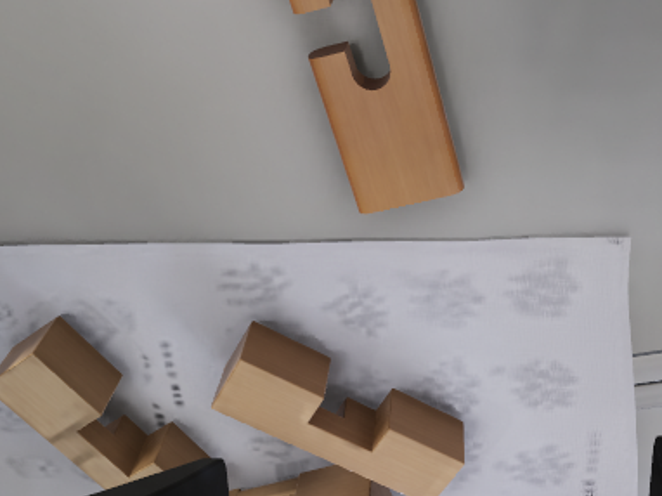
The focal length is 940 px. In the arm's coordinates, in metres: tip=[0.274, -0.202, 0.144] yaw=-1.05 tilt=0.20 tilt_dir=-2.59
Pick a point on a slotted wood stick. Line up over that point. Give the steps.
Slotted wood stick: pixel (404, 143)
Where the gripper would land: (445, 102)
Offset right in the picture ≈ -0.010 m
Offset up in the picture ≈ -0.007 m
Picture right, in the arm's axes = (cos(yaw), sin(yaw)) = (cos(-1.05), sin(-1.05)) = (0.498, -0.867)
Picture up, in the arm's axes = (-sin(yaw), cos(yaw)) = (0.867, 0.498)
Move = offset right × picture right + offset up × picture up = -0.010 × (0.498, -0.867) + (-0.007) × (0.867, 0.498) = (-0.011, 0.005) m
New position = tip + move = (0.274, -0.202) + (-0.011, 0.005) = (0.263, -0.197) m
Length of the move = √((-0.011)² + 0.005²) = 0.012 m
Already lined up (within 0.02 m)? 0.012 < 0.02, so yes
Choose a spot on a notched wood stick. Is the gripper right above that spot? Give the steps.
Notched wood stick: pixel (411, 444)
Where the gripper would land: (445, 102)
Offset right in the picture ≈ -0.010 m
Offset up in the picture ≈ -0.091 m
Picture right, in the arm's axes = (cos(yaw), sin(yaw)) = (cos(-1.05), sin(-1.05)) = (0.498, -0.867)
Picture up, in the arm's axes = (-sin(yaw), cos(yaw)) = (0.867, 0.498)
Move = offset right × picture right + offset up × picture up = -0.010 × (0.498, -0.867) + (-0.091) × (0.867, 0.498) = (-0.084, -0.037) m
New position = tip + move = (0.274, -0.202) + (-0.084, -0.037) = (0.190, -0.239) m
Length of the move = √((-0.084)² + (-0.037)²) = 0.092 m
Lined up (within 0.02 m)? 0.092 ≥ 0.02, so no
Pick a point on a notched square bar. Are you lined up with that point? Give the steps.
Notched square bar: pixel (64, 399)
Where the gripper would land: (445, 102)
Offset right in the picture ≈ -0.103 m
Offset up in the picture ≈ -0.075 m
Picture right, in the arm's axes = (cos(yaw), sin(yaw)) = (cos(-1.05), sin(-1.05)) = (0.498, -0.867)
Picture up, in the arm's axes = (-sin(yaw), cos(yaw)) = (0.867, 0.498)
Move = offset right × picture right + offset up × picture up = -0.103 × (0.498, -0.867) + (-0.075) × (0.867, 0.498) = (-0.116, 0.052) m
New position = tip + move = (0.274, -0.202) + (-0.116, 0.052) = (0.158, -0.150) m
Length of the move = √((-0.116)² + 0.052²) = 0.127 m
Lined up (within 0.02 m)? 0.127 ≥ 0.02, so no
